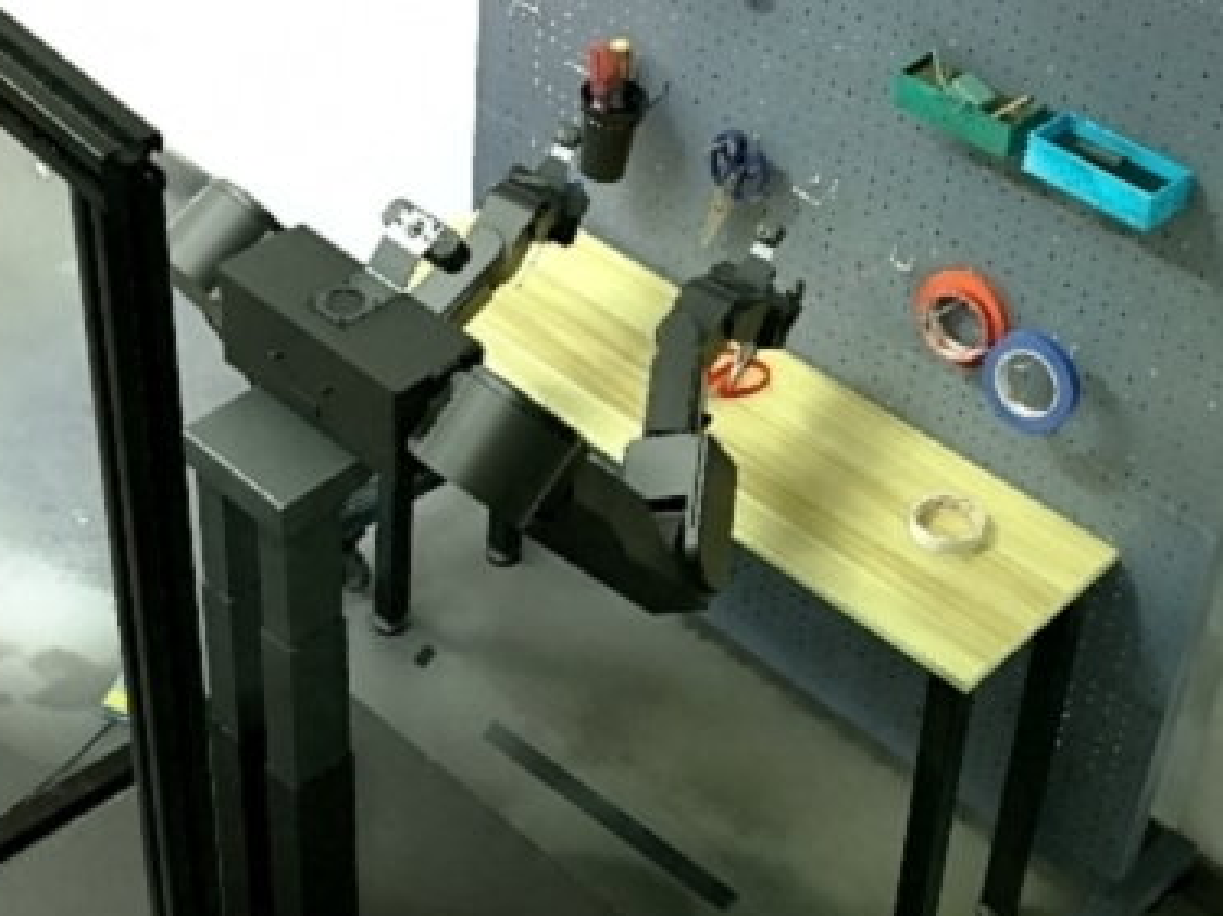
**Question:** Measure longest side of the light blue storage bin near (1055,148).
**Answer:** 0.17 metres

